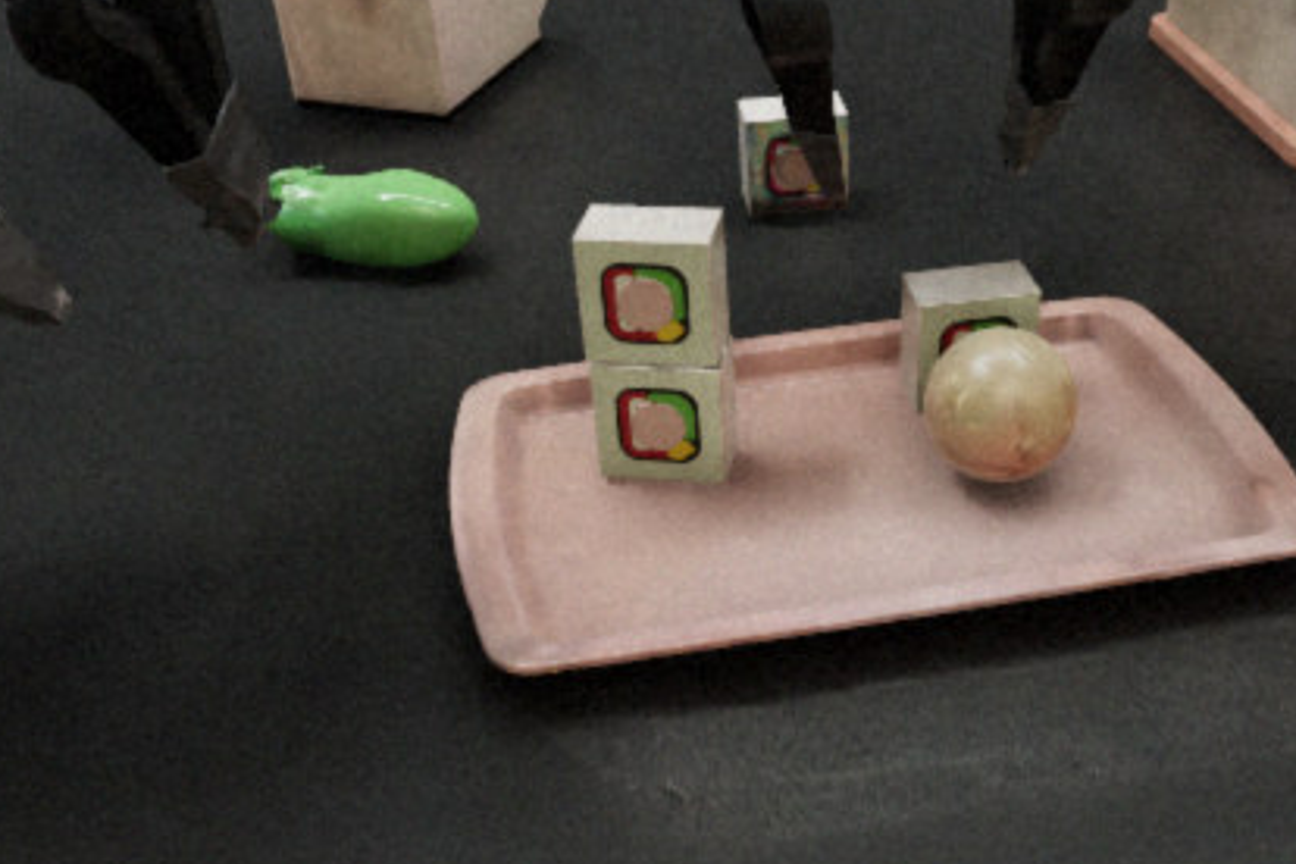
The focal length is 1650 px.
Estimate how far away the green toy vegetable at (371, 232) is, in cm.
56.8
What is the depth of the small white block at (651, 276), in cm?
43.4
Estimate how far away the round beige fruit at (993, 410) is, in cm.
43.9
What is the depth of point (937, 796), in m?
0.374
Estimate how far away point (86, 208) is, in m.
0.624
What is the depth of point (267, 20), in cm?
78.0
